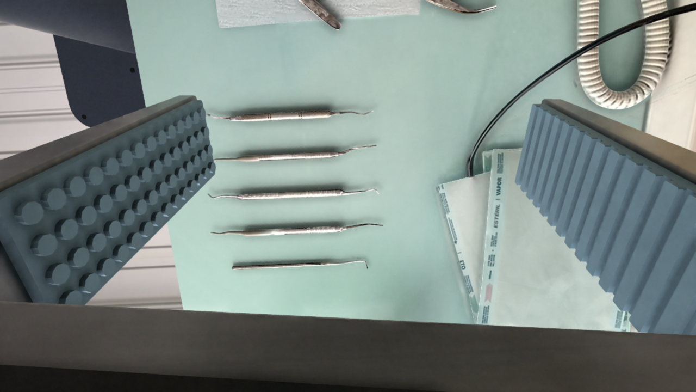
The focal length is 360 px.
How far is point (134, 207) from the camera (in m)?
0.070
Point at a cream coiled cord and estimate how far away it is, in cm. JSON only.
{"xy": [591, 76], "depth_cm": 33.2}
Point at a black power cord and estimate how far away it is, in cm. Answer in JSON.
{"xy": [625, 28], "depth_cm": 24.6}
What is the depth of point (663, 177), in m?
0.051
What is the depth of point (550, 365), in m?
0.022
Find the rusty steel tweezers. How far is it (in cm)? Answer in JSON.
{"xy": [461, 10], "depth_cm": 32.6}
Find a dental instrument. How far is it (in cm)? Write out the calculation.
Pixel: (312, 114)
Edge pixels: (214, 118), (369, 113)
Size in pixels = sqrt((369 - 214)**2 + (118 - 113)**2) = 155 px
Actual size ~ 15.2 cm
Depth = focal length * actual size / size in pixels = 360 * 15.2 / 155 = 35.3 cm
